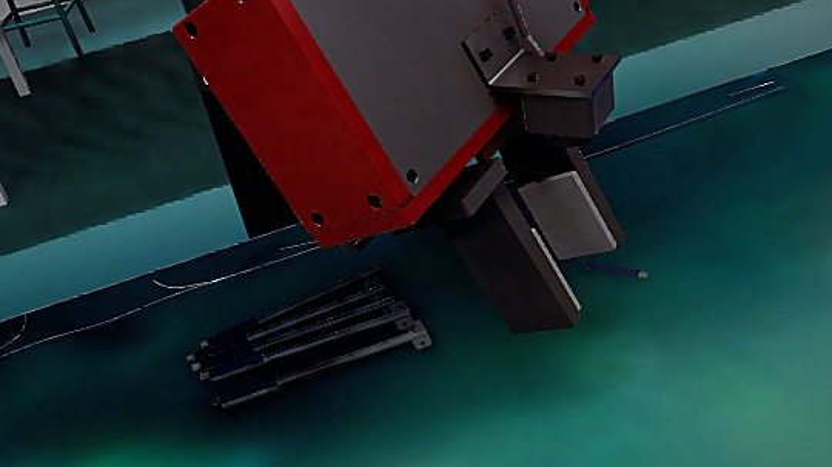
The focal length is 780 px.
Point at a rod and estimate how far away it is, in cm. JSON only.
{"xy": [270, 387], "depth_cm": 33.3}
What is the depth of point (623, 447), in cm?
28.1
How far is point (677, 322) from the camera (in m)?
0.327
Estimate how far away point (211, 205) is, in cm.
202.9
